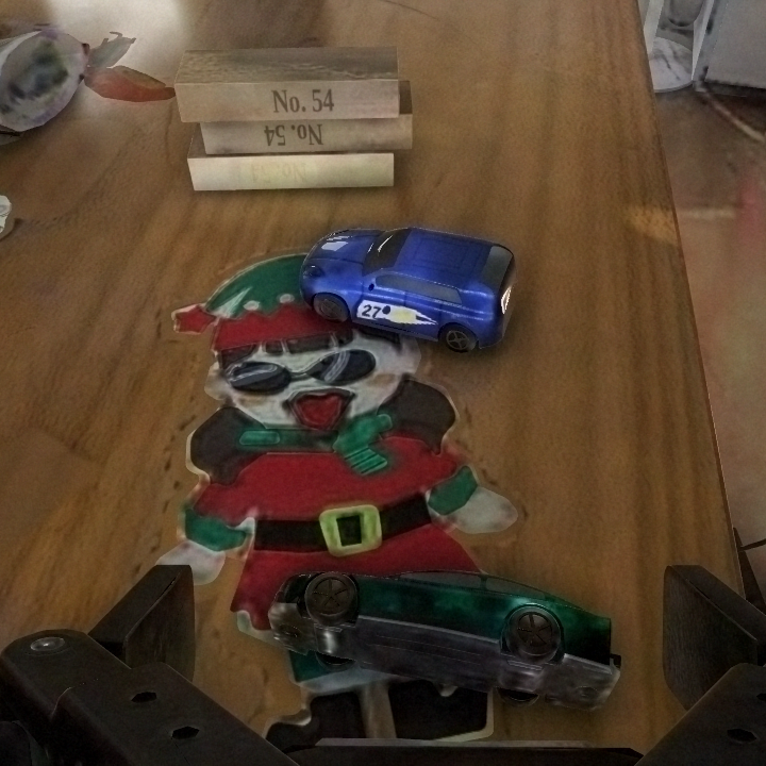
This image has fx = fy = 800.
the wooden block seen at (236, 93) fingertip range: 18.8 centimetres
the blue toy car seen at (373, 266) offset from fingertips: 1.2 centimetres to the left, 7.1 centimetres up and 8.5 centimetres forward
claw alignment to the point at (226, 651): 4.4 centimetres to the left and 2.0 centimetres down
sideways offset of the point at (51, 579) from fingertips: 8.9 centimetres to the left
